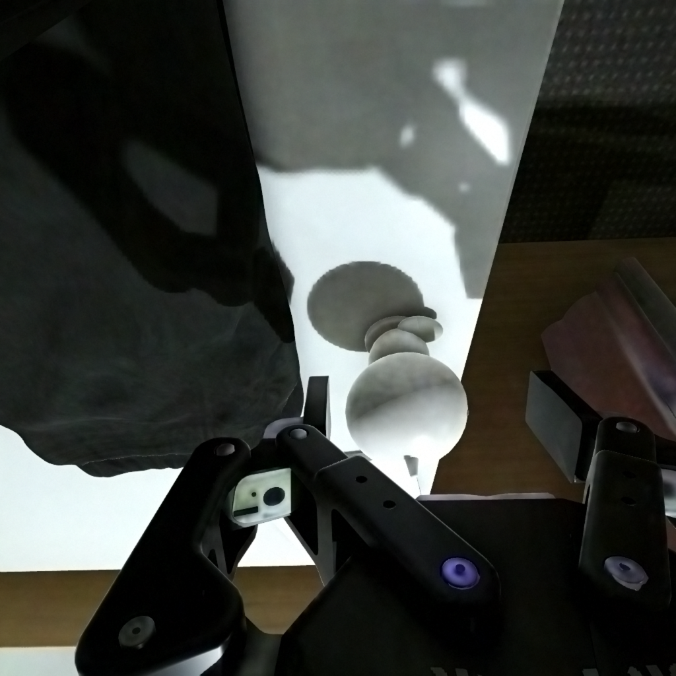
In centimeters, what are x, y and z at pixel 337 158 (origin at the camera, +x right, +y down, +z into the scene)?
(0.0, -5.7, 13.8)

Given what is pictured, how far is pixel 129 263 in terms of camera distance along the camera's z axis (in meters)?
0.14

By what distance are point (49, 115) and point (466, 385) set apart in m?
0.65

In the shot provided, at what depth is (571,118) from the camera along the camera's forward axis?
1010 millimetres

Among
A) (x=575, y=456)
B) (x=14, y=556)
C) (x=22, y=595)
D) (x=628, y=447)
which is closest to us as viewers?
(x=628, y=447)

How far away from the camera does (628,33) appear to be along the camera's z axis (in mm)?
890

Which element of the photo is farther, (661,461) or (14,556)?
(14,556)

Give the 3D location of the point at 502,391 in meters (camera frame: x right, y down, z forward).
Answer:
(0.258, 0.084, 0.678)

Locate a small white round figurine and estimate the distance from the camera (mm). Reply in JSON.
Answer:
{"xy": [423, 416], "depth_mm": 147}

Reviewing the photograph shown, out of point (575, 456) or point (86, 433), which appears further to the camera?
point (86, 433)

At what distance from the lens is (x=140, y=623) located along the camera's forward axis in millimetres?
66

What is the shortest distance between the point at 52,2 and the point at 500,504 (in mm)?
112

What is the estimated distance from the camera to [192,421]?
0.708 ft

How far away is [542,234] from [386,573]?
4.413ft

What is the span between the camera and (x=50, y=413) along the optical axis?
0.20 metres

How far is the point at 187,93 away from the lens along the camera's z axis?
4.18 inches

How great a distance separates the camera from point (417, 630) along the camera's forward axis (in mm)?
65
